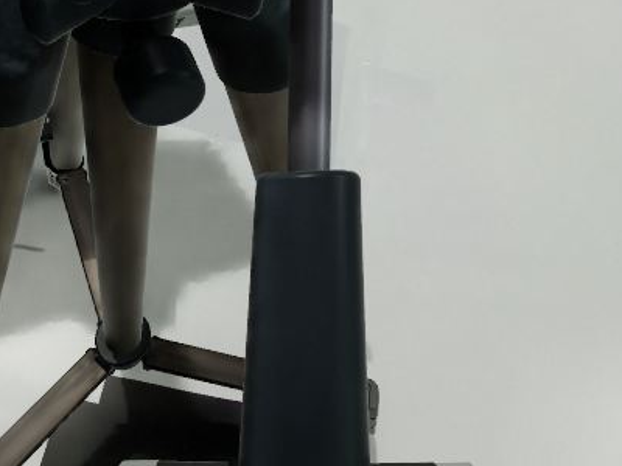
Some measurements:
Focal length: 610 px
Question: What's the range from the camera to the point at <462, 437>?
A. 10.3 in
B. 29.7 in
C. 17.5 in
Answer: C

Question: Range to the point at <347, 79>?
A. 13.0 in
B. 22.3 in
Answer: B

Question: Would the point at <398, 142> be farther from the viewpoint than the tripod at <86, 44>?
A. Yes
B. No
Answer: A

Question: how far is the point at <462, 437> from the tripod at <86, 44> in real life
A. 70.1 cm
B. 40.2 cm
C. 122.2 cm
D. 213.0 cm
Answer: B

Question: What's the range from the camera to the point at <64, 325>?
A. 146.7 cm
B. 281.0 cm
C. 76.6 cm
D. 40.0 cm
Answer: D

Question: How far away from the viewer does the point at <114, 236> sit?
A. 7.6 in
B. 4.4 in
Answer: A

